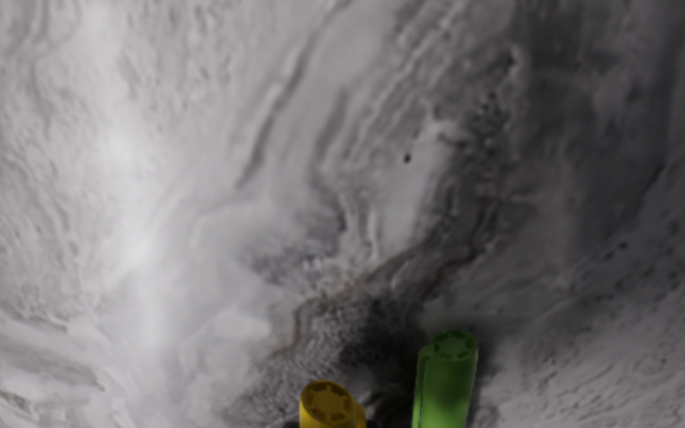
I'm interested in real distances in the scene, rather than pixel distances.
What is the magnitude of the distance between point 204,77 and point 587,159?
8.4 cm

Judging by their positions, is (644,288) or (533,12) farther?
(644,288)

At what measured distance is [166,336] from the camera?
0.105 metres

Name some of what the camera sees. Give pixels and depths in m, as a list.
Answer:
- yellow pen cap [318, 406]: 0.078 m

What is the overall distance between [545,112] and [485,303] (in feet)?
0.160

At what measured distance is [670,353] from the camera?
4.09 inches

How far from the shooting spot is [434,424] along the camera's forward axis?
10.1 centimetres

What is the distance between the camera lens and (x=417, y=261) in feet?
0.310

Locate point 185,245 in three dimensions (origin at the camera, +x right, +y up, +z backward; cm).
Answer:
(-3.9, -0.8, -9.4)

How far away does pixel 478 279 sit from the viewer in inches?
3.79

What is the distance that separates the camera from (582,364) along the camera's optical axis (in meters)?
0.106

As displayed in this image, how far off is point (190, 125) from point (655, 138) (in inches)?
3.95

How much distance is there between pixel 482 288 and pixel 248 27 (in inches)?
3.19

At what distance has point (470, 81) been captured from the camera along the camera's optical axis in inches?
3.08

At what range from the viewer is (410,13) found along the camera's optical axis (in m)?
0.074

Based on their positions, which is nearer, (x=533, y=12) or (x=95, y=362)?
(x=533, y=12)

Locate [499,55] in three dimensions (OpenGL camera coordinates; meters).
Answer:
(0.031, 0.032, -0.076)
